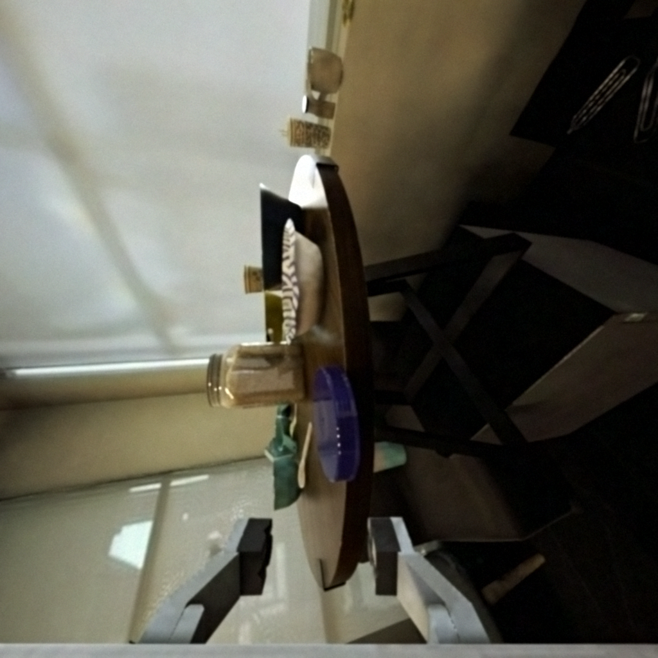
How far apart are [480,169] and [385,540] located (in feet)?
4.551

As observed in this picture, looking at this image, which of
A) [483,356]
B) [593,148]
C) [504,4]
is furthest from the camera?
[593,148]

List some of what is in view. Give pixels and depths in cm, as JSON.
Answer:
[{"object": "purple lid", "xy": [330, 432], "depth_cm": 18.2}, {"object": "large teal measuring cup", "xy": [286, 495], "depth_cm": 45.4}, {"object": "patterned bowl", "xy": [301, 315], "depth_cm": 24.8}]

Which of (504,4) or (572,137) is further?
(572,137)

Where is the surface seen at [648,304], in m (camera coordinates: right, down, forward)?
(0.546, -0.041, 0.406)

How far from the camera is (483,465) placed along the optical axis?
921 millimetres

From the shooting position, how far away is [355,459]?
0.166m

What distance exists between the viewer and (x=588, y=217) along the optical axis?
2.791 ft

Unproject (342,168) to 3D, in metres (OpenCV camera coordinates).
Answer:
(0.054, -0.632, 0.933)

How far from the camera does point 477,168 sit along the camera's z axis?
1031 millimetres

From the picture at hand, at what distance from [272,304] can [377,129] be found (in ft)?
2.598

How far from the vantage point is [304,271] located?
0.779ft

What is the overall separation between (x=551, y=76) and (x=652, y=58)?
0.237m

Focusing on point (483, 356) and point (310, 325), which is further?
point (483, 356)

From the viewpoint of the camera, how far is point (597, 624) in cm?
85.9

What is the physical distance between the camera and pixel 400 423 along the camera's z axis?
1468 millimetres

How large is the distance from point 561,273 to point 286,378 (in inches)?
22.09

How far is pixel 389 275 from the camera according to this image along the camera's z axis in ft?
1.487
